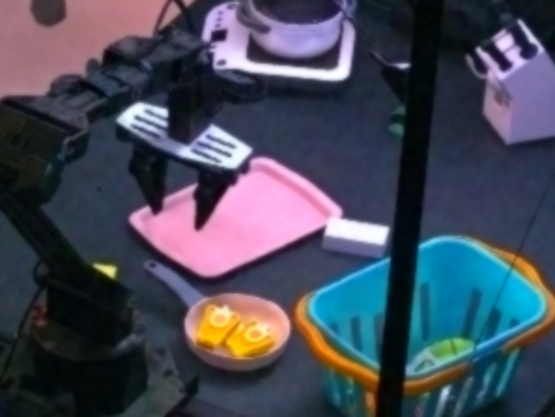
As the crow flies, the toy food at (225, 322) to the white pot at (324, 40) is 0.54 m.
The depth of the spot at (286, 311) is 4.63 m.
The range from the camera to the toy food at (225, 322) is 4.56 m.
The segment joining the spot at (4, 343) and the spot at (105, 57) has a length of 0.40 m.
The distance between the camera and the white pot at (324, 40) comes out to 4.98 m.
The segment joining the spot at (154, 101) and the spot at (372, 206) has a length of 0.32 m.
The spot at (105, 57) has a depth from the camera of 4.28 m.
